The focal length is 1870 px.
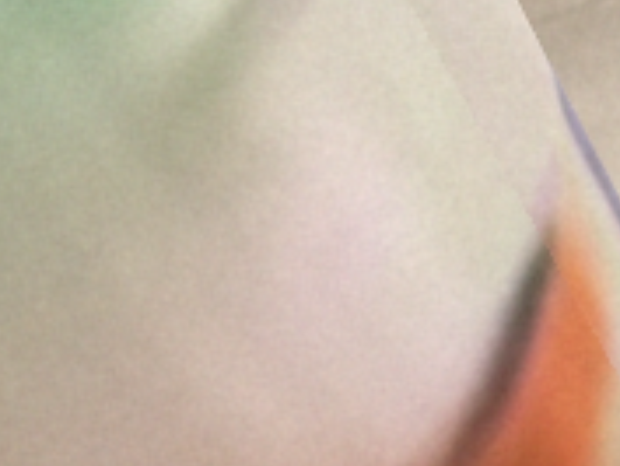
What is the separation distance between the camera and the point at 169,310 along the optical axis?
0.373 ft

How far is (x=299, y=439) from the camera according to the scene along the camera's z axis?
0.121 m

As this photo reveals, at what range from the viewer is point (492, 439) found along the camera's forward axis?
0.130 m

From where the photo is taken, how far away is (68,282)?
11.0cm

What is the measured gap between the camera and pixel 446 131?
0.126 m

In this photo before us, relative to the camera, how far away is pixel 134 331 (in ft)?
0.372

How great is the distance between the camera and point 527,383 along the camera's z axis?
0.435 feet

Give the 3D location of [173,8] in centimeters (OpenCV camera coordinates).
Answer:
(-0.8, -1.3, 10.8)

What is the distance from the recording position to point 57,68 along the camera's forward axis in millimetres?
105

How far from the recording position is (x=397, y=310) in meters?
0.123
